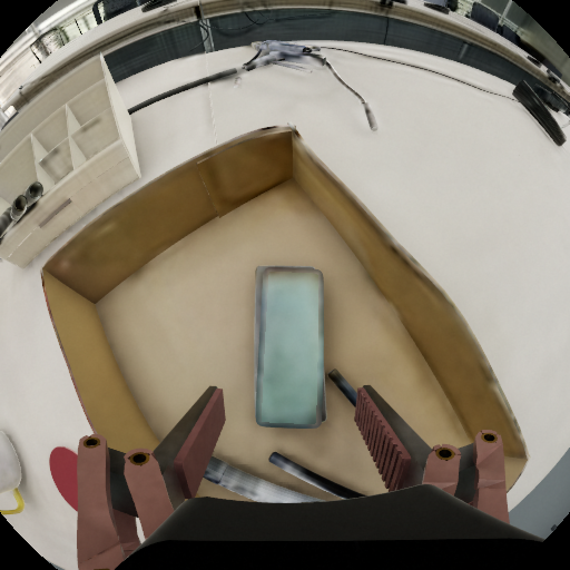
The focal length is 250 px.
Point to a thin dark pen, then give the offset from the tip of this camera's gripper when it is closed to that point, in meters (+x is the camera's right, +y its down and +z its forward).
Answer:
(349,391), offset (0.043, 0.016, 0.044)

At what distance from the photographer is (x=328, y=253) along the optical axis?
20.3cm

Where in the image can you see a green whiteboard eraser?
(300, 367)

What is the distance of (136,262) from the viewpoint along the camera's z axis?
191mm

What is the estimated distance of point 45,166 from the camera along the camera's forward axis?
0.547 feet

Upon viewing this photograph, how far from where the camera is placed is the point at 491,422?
12.3 cm

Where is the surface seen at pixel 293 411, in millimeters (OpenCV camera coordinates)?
(5, 77, 140)

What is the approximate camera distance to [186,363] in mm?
178

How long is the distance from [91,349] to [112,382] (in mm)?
30

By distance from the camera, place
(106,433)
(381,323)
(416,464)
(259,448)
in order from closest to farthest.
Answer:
(416,464) → (106,433) → (259,448) → (381,323)

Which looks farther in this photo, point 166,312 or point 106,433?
point 166,312

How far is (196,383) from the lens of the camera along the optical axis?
6.85 inches

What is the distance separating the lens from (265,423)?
0.138 metres

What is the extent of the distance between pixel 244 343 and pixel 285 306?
0.163 feet

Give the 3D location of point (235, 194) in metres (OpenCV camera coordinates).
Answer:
(-0.042, -0.077, 0.200)

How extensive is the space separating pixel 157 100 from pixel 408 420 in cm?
49.7

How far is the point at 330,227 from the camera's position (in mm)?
209

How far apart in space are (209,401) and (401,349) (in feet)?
0.493

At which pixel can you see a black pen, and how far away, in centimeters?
[337,490], 14.2 centimeters

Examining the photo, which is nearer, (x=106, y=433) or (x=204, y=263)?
(x=106, y=433)
